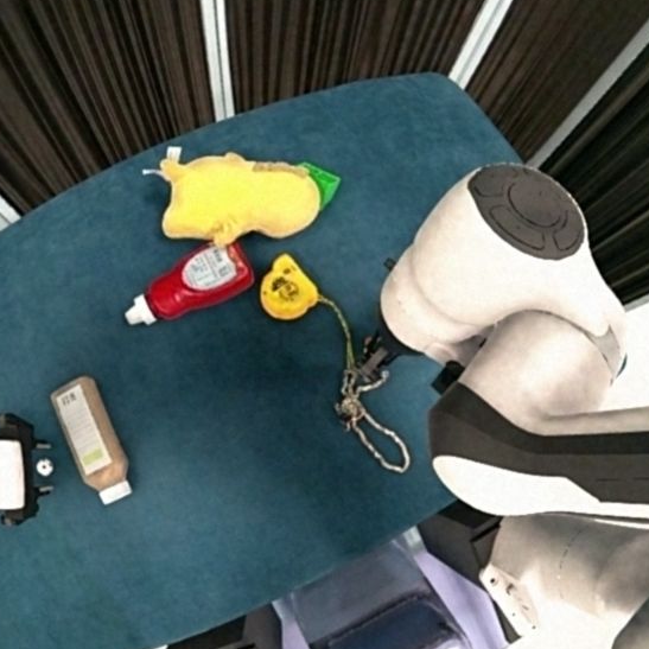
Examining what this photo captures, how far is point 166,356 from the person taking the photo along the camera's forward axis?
508 millimetres

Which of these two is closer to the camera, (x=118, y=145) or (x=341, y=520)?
(x=341, y=520)

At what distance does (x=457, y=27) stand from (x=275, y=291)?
2.219 ft

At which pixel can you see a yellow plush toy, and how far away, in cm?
(271, 204), 48.2 cm

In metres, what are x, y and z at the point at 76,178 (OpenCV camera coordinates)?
(-0.479, -0.302, 0.655)

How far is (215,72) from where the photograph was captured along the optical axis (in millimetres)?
691

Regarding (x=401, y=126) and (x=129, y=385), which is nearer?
(x=129, y=385)

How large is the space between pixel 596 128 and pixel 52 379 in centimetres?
147.7

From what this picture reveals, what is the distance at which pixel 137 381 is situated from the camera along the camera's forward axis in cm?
49.4

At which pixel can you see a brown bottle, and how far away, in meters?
[86, 444], 0.424 meters

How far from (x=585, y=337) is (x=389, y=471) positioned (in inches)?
13.88

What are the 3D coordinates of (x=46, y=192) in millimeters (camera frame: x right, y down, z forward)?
(-524, -271, 619)

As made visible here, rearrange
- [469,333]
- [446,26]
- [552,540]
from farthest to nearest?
[446,26] > [552,540] > [469,333]

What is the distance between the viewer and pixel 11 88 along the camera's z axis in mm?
402

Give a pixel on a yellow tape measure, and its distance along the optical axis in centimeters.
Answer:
[282, 299], 51.0 centimeters

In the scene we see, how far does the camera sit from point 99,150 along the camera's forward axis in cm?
64.6

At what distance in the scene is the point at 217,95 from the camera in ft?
2.468

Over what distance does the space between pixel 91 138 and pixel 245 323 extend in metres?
0.483

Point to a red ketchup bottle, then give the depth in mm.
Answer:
(212,275), 495 mm

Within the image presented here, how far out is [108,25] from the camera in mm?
444

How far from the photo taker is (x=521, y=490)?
0.178 m
